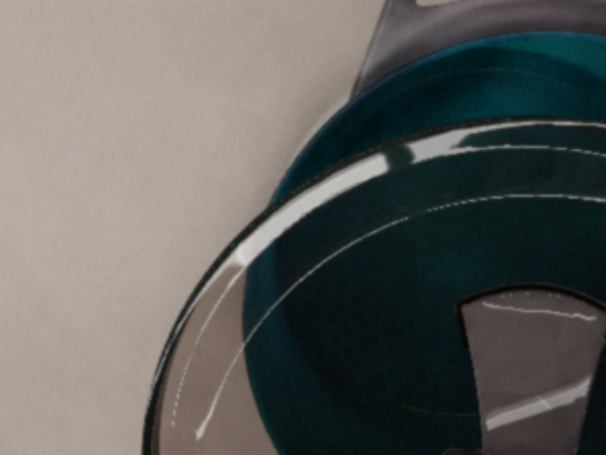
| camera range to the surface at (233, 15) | 11.8 in. |
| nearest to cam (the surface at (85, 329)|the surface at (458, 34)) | The surface at (458, 34). |
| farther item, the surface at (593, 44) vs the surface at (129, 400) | The surface at (129, 400). |
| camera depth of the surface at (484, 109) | 11.9 in. |
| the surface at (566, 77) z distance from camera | 11.8 in. |
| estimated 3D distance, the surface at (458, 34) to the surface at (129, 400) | 5.9 in. |
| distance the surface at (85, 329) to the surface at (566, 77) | 5.6 in. |
